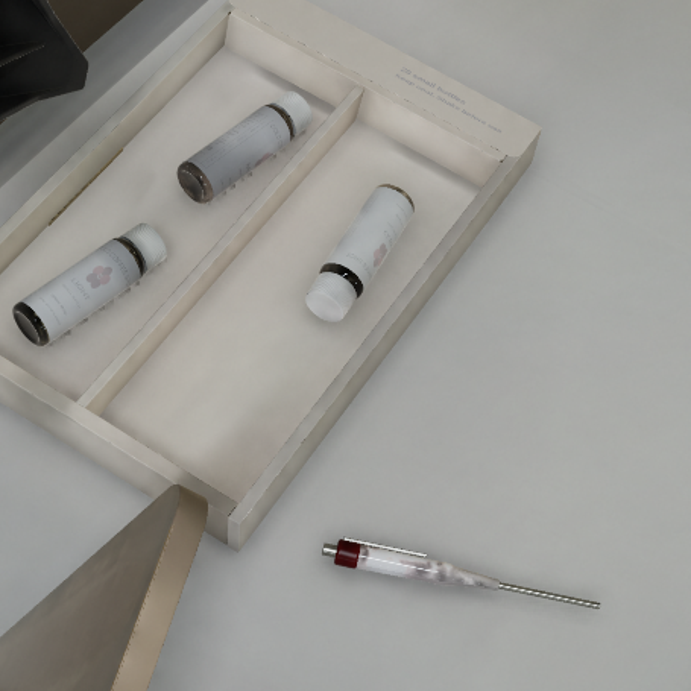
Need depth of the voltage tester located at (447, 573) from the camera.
Approximately 71.5 cm.

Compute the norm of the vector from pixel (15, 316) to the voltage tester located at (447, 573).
Approximately 23.3 cm.

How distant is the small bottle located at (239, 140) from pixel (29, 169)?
Approximately 10.8 cm.

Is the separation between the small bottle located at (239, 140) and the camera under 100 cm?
Yep.

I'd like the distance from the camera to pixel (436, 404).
Approximately 77.4 cm.

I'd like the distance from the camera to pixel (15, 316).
Approximately 75.8 cm.

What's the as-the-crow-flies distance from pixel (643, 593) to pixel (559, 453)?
Approximately 7.8 cm.

